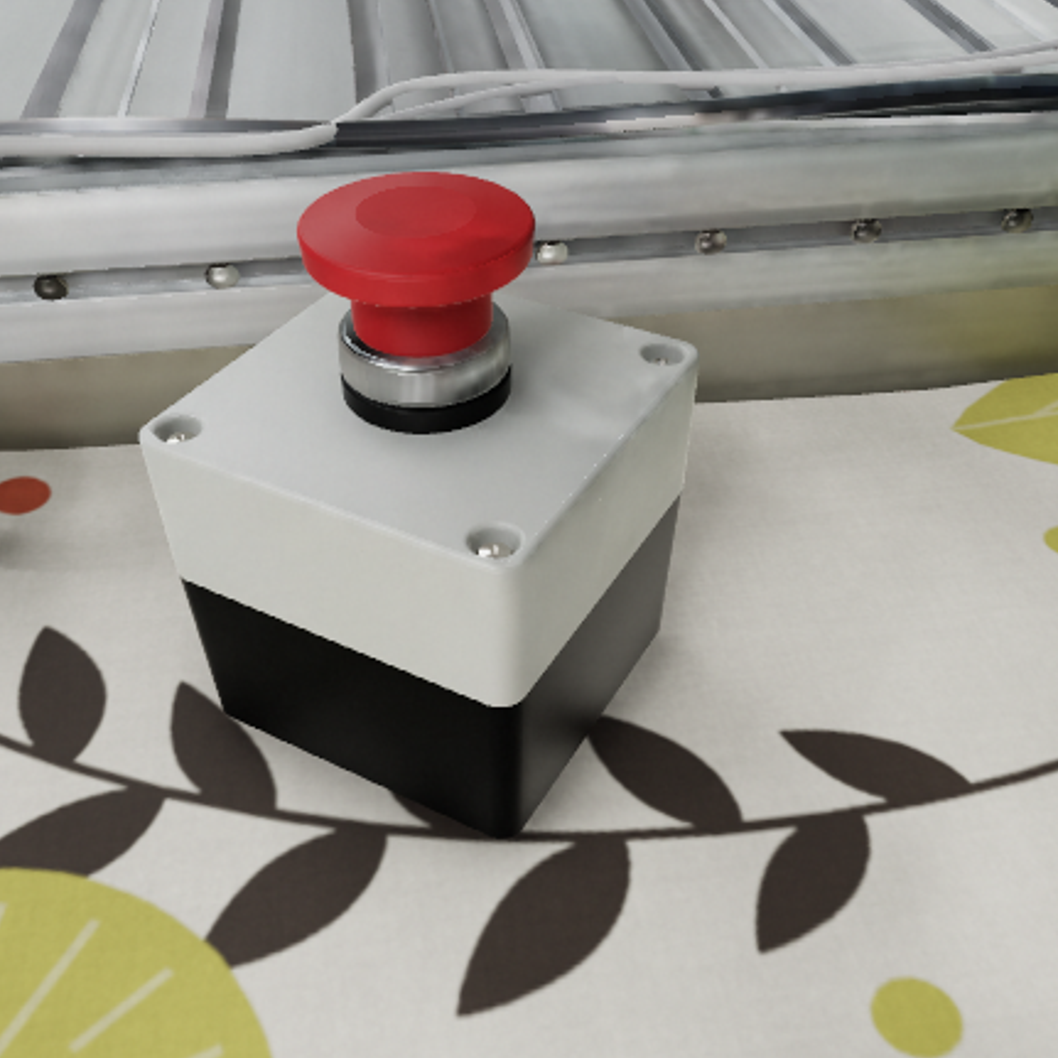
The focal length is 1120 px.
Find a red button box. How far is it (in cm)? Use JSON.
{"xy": [482, 607], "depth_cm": 16.5}
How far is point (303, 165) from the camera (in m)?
0.256
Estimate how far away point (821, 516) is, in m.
0.275
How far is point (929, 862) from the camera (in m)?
0.205
